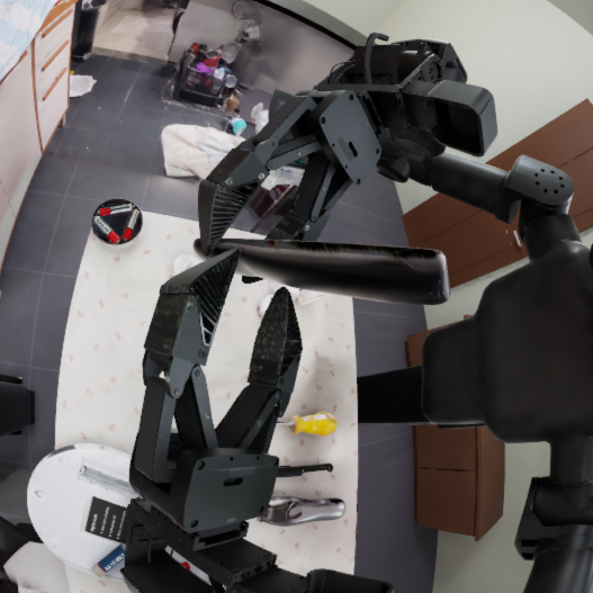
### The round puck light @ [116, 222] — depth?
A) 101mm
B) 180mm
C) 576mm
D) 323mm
D

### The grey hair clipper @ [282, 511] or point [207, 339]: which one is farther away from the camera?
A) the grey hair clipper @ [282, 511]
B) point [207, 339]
A

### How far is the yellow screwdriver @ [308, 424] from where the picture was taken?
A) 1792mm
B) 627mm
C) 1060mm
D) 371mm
D

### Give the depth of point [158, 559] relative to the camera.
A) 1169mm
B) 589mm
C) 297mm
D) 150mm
D

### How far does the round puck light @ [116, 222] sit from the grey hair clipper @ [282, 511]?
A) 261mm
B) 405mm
B

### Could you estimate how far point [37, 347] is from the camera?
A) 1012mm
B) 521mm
A

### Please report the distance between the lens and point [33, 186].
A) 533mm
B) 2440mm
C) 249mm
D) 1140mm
D

